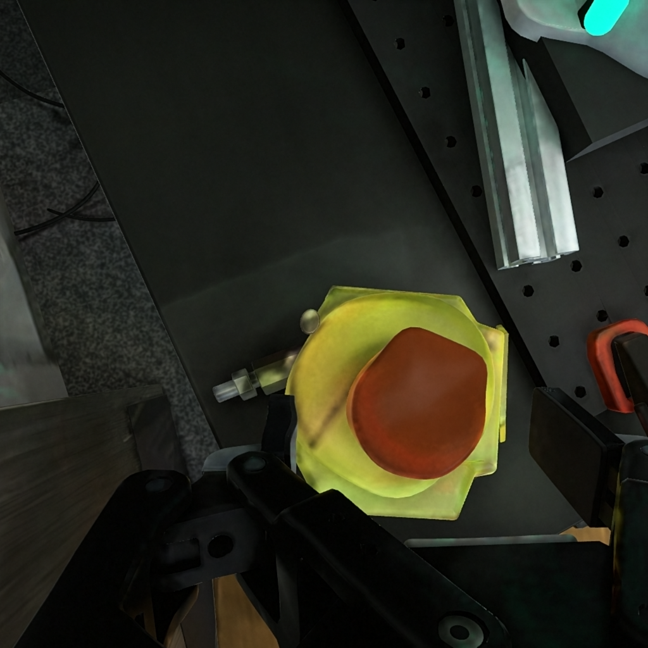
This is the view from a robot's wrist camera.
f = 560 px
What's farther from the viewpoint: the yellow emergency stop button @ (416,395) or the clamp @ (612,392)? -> the clamp
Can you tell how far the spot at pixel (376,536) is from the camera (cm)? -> 8.6 cm
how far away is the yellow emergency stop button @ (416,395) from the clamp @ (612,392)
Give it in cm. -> 13.0 cm
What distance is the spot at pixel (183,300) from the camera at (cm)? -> 25.9 cm
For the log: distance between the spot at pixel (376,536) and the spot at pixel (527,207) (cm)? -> 18.1 cm
